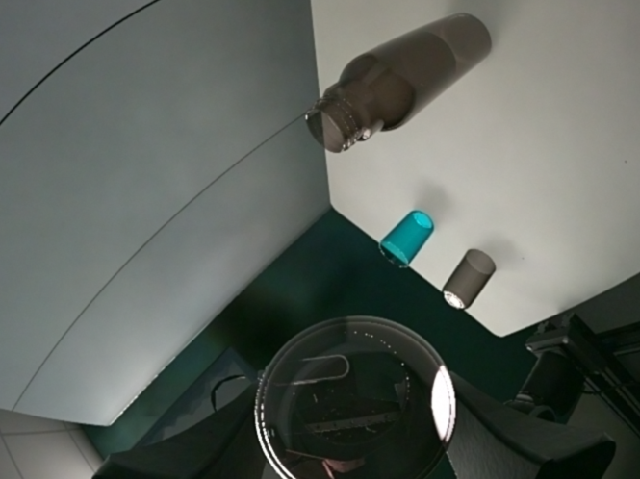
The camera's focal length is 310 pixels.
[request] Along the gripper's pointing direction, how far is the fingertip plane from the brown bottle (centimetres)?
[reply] 10.3 centimetres
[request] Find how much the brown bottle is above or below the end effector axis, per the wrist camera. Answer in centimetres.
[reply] Up by 14.9 centimetres
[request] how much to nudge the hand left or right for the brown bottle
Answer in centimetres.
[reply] Right by 3.1 centimetres
